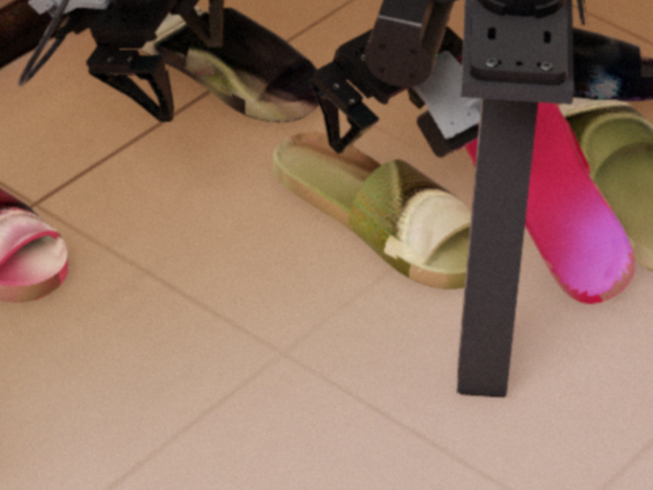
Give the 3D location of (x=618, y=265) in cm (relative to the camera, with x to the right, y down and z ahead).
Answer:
(25.6, 1.8, 206.4)

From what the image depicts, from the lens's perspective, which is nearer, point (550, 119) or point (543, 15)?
point (543, 15)

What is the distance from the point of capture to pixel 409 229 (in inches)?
82.27

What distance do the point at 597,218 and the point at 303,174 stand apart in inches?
11.08

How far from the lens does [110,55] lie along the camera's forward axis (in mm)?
2005

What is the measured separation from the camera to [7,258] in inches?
81.99

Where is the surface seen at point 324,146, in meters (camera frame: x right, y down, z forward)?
(-0.002, -0.093, 2.218)

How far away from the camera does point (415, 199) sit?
2.104 metres

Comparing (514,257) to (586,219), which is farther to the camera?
(586,219)

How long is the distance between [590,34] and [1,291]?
0.633m

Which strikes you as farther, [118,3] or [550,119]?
[550,119]

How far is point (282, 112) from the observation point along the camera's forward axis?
7.410 ft

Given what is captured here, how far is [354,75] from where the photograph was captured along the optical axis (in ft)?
6.600

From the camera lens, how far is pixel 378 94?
6.561 ft

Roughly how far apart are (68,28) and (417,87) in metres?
0.310

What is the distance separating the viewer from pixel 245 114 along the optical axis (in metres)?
2.273

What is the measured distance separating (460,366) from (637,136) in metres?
0.333
